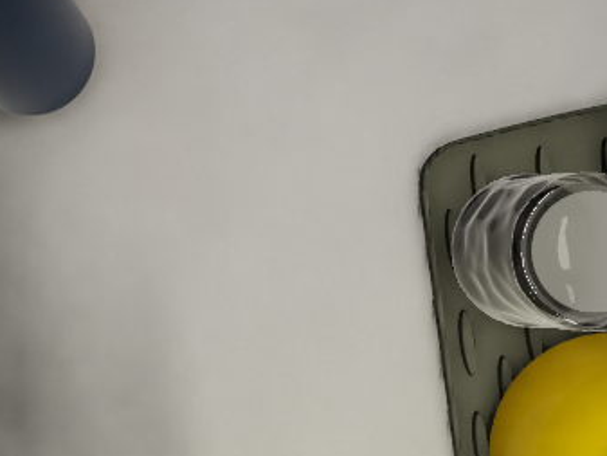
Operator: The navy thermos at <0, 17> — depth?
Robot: Approx. 259 mm.
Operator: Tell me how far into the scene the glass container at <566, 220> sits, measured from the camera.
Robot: Approx. 330 mm.
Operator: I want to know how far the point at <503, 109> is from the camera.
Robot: Approx. 411 mm.
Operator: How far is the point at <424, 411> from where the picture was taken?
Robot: Approx. 404 mm.
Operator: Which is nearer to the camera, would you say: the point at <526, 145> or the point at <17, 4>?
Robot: The point at <17, 4>.
